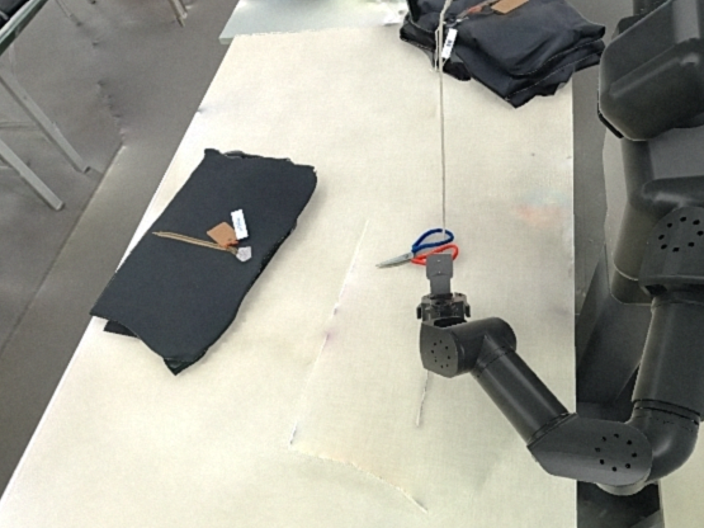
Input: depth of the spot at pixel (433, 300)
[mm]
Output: 898 mm
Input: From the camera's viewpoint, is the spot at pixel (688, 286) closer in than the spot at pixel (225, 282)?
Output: yes
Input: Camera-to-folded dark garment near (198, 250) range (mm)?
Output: 1341 mm
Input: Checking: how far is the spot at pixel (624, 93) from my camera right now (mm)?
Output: 720 mm
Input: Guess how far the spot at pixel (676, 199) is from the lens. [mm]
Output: 718 mm
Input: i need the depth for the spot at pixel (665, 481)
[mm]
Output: 1132 mm
